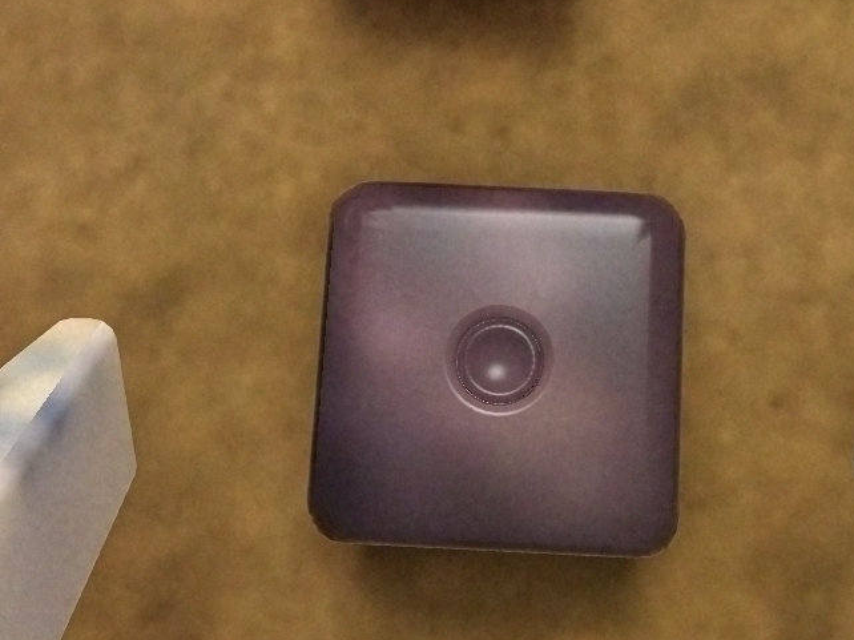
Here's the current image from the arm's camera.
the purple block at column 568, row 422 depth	11.5 centimeters.
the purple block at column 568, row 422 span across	3.5 centimeters.
